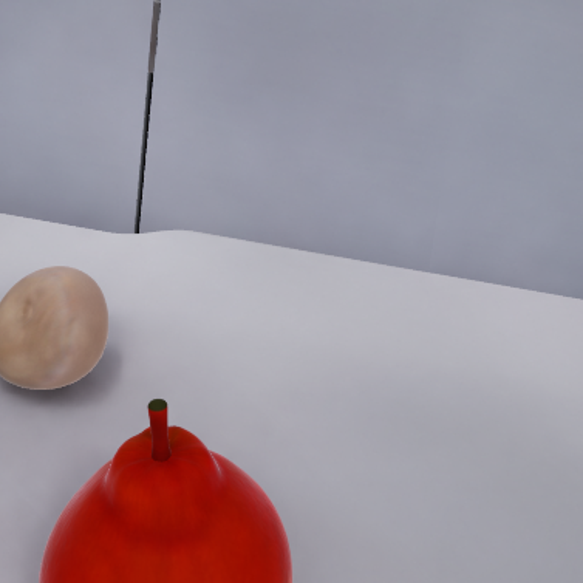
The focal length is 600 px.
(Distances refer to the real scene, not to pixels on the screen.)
As the crow flies, point 450,537 to point 569,178 is 0.286m.
Of the two, point 30,242 and point 339,464, the one nearest the camera is point 339,464.
From where the picture was taken, point 529,464 is about 0.339m away.
